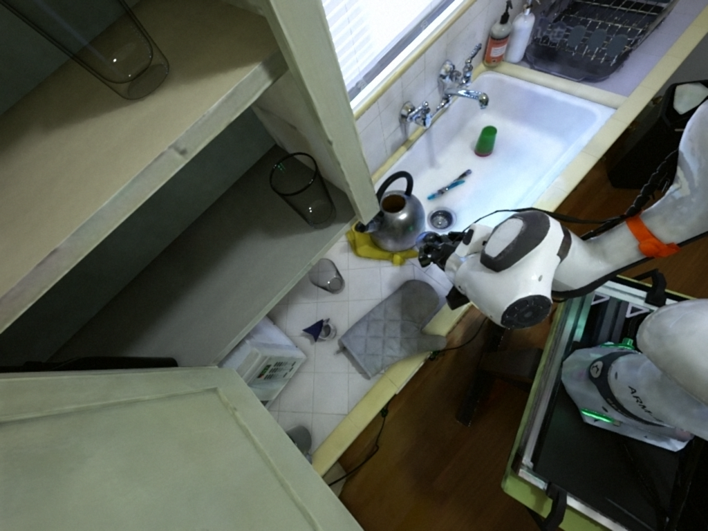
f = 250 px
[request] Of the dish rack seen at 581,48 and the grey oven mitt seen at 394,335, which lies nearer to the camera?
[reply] the grey oven mitt
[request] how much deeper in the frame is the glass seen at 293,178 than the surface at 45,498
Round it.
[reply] roughly 28 cm
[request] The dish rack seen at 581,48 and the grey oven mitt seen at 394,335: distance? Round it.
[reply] roughly 125 cm
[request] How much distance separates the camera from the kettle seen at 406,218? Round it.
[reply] roughly 74 cm
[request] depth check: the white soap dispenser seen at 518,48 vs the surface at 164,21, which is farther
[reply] the white soap dispenser seen at 518,48
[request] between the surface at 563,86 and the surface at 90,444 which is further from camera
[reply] the surface at 563,86
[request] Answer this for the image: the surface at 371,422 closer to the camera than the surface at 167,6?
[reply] no
